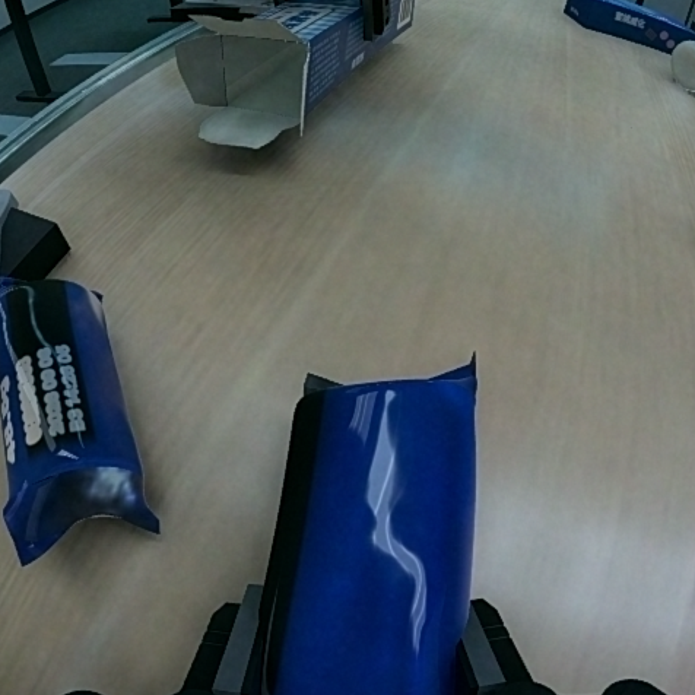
Prompt: If you measured straight from the long open blue box near (238,73) to the large blue box near (586,5) with a ruler, what would you get? A rough figure will do. Reply in plain English.
Response: Roughly 54 cm.

Prompt: Looking at this photo, what's the depth of the large blue box near (586,5)? A rough figure will do. Reply in plain English.
Response: Somewhere near 42 cm.

Prompt: Is the spot at pixel (221,516) nearer to the camera than the long open blue box near (238,73), or the other way round? Reply in plain English.
Response: Should be the spot at pixel (221,516).

Prompt: how about the spot at pixel (564,555), is it farther than 5 cm from the camera
Yes or no?
Response: Yes

Prompt: farther from camera: the spot at pixel (244,340) or the spot at pixel (438,126)? Reply in plain English.
Response: The spot at pixel (438,126) lies farther out.

Prompt: How far does the spot at pixel (113,513) lie from the point of view of this shot? A rough figure will do. Reply in plain English.
Response: Its depth is about 11 cm.

